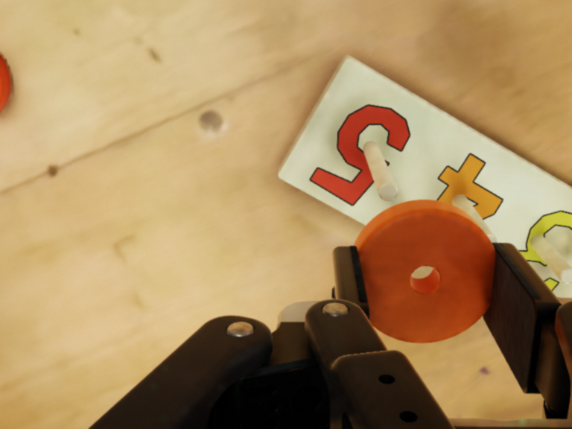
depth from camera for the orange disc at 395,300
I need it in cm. 16.3 centimeters
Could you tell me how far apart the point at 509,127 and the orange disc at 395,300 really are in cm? 12.0 centimeters
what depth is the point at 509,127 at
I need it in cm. 25.0 centimeters
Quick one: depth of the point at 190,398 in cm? 9.9 centimeters
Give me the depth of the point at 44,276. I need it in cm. 27.8 centimeters
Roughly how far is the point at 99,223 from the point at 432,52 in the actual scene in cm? 15.3 centimeters
